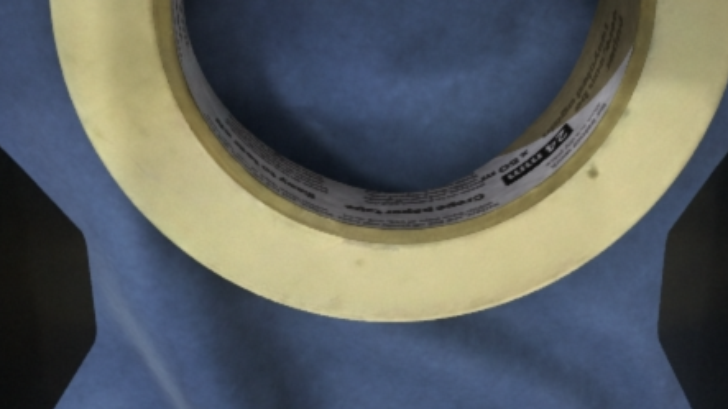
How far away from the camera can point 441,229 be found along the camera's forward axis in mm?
172

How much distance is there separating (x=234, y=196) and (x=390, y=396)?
70 mm

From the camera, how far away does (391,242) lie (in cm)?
17.2

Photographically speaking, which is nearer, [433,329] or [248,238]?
[248,238]

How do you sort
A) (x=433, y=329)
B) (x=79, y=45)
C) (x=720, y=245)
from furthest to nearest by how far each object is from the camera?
(x=433, y=329) > (x=79, y=45) > (x=720, y=245)

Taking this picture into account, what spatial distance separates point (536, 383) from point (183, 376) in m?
0.07

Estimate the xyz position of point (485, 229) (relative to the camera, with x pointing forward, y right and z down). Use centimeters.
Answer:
(17.2, 2.1, 0.4)

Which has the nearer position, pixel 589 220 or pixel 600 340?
pixel 589 220

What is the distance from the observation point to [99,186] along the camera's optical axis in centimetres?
17.3

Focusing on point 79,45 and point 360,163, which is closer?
point 79,45

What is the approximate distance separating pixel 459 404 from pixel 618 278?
4.4 cm

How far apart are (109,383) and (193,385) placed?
0.03 m

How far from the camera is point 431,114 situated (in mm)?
190

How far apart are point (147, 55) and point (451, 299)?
0.07m

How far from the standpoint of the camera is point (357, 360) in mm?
209

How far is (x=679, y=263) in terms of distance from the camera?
0.297ft

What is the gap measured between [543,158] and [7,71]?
0.313 ft

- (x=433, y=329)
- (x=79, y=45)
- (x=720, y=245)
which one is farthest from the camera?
(x=433, y=329)

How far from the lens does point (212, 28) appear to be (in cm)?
17.7

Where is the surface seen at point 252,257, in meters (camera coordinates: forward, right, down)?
(0.171, -0.019, 0.009)

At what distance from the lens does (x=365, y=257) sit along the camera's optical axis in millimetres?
173

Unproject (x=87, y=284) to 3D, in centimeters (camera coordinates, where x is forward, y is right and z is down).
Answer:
(9.9, -2.7, 0.8)

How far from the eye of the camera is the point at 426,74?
0.615 ft
